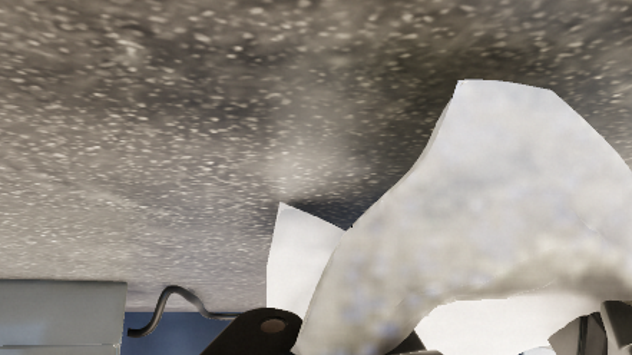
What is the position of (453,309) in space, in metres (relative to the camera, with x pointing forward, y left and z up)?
(0.138, -0.030, -0.029)

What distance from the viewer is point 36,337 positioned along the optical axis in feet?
1.273

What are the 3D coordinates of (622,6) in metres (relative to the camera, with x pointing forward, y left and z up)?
(0.093, -0.048, 0.027)

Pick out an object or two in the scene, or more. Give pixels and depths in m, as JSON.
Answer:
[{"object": "black power cord", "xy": [207, 314], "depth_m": 0.570}]

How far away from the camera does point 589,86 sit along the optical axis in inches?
4.82

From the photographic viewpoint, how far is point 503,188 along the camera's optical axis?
95 mm

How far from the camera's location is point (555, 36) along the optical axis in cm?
10.3

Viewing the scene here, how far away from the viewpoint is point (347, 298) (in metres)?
0.085

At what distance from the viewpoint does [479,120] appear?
0.100 metres

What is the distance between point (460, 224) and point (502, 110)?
0.023 meters

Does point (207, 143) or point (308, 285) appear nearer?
point (207, 143)

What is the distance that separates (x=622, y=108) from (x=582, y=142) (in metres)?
0.037

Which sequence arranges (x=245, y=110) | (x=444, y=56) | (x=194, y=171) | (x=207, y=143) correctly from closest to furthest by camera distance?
(x=444, y=56), (x=245, y=110), (x=207, y=143), (x=194, y=171)

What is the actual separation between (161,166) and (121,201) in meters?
0.044

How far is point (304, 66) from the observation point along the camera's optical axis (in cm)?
11.5

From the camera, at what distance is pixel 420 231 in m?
0.090

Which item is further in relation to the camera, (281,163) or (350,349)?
(281,163)

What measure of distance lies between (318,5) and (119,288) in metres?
0.352
